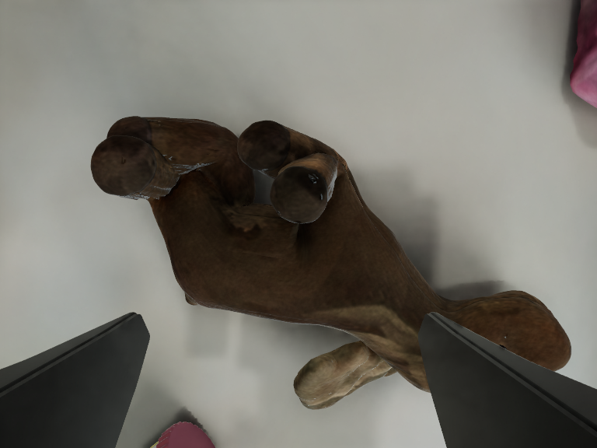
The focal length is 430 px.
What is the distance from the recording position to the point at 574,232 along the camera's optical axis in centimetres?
23.6

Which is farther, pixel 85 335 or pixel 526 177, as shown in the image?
pixel 526 177

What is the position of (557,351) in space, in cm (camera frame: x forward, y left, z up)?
(18.1, -11.0, -5.4)

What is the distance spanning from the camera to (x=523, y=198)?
236 millimetres

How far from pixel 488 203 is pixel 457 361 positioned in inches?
6.59

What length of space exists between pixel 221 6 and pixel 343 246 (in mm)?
156

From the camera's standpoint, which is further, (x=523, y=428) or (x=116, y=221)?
(x=116, y=221)

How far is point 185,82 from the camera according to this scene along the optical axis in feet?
0.776

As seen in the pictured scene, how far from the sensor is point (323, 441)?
0.787 ft

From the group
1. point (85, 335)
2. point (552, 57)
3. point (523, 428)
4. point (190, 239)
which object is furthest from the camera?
point (552, 57)

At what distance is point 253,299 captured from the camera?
0.185 metres

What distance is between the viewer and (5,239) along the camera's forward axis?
0.240m

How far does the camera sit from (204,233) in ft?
0.622

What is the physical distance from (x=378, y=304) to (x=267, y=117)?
0.122m

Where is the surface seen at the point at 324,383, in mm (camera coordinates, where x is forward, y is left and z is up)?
(187, -11, -70)

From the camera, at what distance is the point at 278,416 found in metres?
0.240

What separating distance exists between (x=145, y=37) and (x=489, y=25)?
189mm
